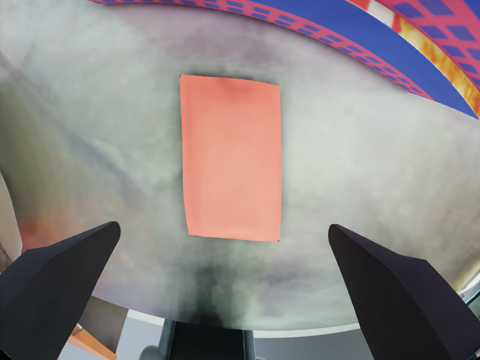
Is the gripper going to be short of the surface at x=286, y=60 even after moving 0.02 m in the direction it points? Yes.
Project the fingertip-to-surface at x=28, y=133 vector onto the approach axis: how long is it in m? About 0.040 m.
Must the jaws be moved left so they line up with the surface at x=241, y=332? No.
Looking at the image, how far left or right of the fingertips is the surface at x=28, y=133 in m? Left by 0.156 m.
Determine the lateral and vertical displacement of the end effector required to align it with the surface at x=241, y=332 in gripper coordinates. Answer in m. Right by 0.010 m, down by 0.399 m.
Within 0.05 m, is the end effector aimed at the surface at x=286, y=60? No.
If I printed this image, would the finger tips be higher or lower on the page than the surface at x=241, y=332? Higher.
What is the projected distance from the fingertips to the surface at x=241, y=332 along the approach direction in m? About 0.197 m.
